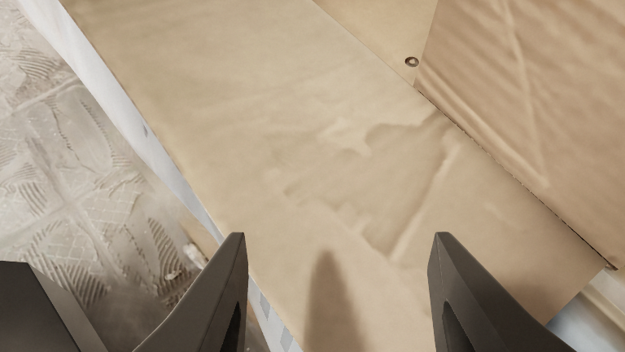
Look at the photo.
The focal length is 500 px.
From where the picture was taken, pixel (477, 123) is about 19.8 cm away.
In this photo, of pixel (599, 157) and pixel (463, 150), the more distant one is pixel (463, 150).
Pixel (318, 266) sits 18.1 cm from the camera.
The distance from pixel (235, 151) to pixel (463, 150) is 9.2 cm.
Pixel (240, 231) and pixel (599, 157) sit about 12.2 cm from each other.
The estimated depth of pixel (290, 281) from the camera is 17.8 cm.
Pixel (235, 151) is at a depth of 19.1 cm.
